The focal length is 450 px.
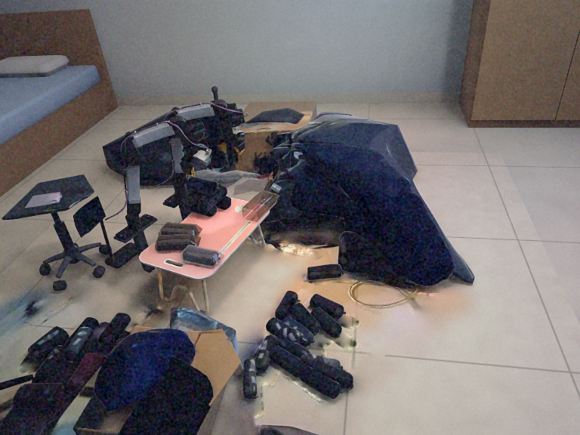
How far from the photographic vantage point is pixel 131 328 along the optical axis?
200.4cm

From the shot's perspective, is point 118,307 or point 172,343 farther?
point 118,307

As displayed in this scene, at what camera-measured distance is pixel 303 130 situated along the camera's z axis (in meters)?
2.554

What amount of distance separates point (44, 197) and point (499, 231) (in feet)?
7.514

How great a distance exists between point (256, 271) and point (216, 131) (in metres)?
0.956

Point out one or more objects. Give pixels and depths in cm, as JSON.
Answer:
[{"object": "sleeved dark pouch", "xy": [198, 253], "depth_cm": 190.6}, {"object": "pink lap desk", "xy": [232, 234], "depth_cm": 209.7}, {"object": "black furniture", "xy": [83, 226], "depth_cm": 208.3}, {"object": "black rounded cylinder", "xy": [319, 270], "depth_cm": 215.0}]

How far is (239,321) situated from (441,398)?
881 millimetres

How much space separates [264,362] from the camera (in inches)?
68.33

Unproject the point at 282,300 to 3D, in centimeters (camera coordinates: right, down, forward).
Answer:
(-3.6, 37.5, 200.8)

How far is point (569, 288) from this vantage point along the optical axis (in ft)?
6.584

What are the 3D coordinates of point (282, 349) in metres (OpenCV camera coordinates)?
(-0.029, 0.525, 1.781)

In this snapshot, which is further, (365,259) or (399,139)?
(399,139)

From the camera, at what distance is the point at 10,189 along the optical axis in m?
3.189

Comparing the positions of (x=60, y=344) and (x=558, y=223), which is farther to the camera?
(x=558, y=223)

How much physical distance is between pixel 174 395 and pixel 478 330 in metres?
1.230

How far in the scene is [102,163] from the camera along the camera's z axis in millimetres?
3435

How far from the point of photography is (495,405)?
5.166ft

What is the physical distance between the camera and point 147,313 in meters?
2.070
